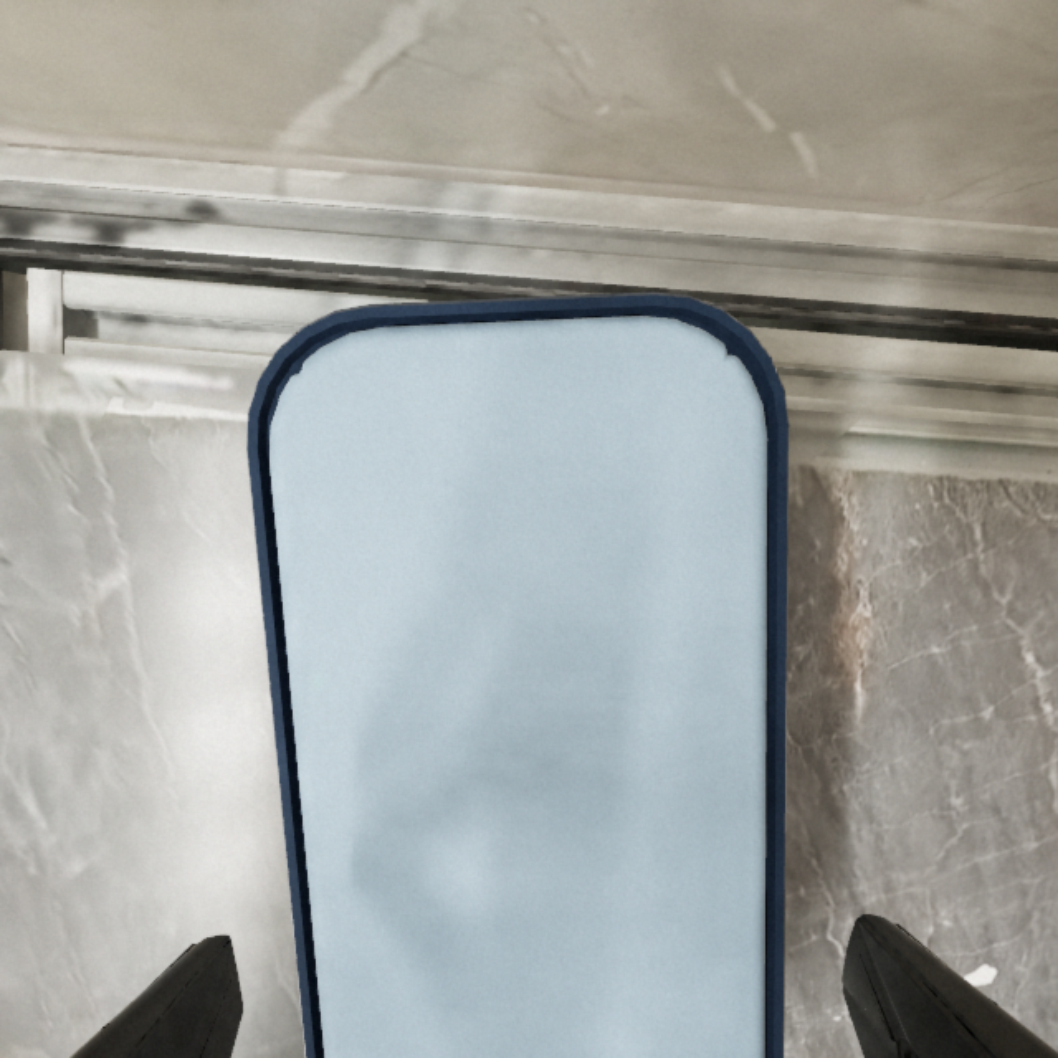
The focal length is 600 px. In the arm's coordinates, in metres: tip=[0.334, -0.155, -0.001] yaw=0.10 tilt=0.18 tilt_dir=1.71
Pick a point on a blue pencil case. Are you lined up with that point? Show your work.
Blue pencil case: pixel (536, 549)
Spot straight below the gripper: (539, 855)
Gap right in the picture ~ 0.001 m
Gap up in the picture ~ 0.058 m
Picture right, in the arm's axes = (cos(yaw), sin(yaw)) = (cos(0.10), sin(0.10)) = (0.995, 0.100)
Picture up, in the arm's axes = (-sin(yaw), cos(yaw)) = (-0.100, 0.995)
Move = gap right * picture right + gap up * picture up = 0.001 * (0.995, 0.100) + 0.058 * (-0.100, 0.995) = (-0.005, 0.058) m
New position = tip + move = (0.334, -0.155) + (-0.005, 0.058) = (0.329, -0.097) m
Length of the move = sqrt((-0.005)**2 + 0.058**2) = 0.058 m
Lined up (within 0.02 m)? 0.058 >= 0.02, so no
